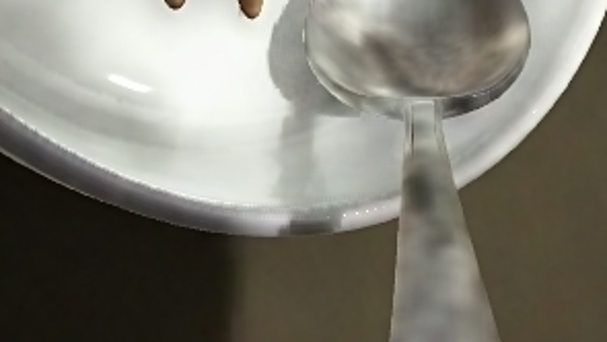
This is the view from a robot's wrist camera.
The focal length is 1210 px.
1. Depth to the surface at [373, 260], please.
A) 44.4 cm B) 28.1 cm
B)
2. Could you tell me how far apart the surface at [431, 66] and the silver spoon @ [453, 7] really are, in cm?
1.6 cm
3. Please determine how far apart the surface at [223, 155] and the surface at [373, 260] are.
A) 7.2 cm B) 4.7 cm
A)
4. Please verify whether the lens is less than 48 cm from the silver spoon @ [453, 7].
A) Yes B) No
A)
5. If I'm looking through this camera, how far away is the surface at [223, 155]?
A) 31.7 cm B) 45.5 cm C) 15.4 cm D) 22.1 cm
D)
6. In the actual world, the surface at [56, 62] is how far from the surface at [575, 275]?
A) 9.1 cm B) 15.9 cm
B)
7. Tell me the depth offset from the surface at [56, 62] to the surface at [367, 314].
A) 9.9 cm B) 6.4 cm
B)
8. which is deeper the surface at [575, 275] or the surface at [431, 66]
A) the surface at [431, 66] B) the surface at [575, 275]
B)
